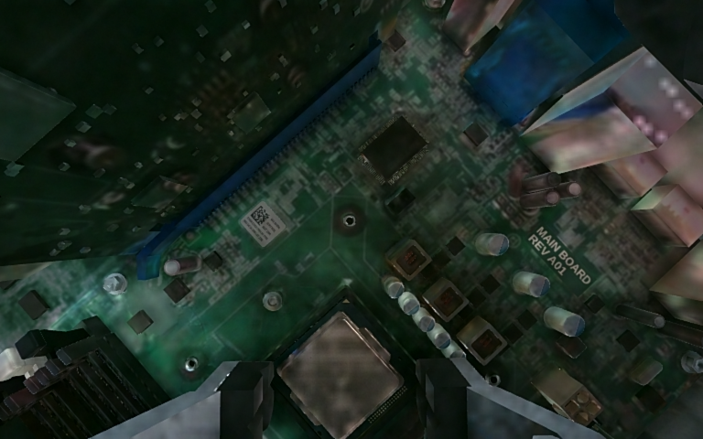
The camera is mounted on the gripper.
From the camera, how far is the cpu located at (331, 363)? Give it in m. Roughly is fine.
0.08
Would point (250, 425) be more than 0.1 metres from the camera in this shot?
no
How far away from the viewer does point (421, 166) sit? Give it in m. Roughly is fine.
0.09
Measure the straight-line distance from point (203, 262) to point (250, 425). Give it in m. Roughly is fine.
0.05
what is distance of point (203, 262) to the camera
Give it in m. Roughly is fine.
0.09
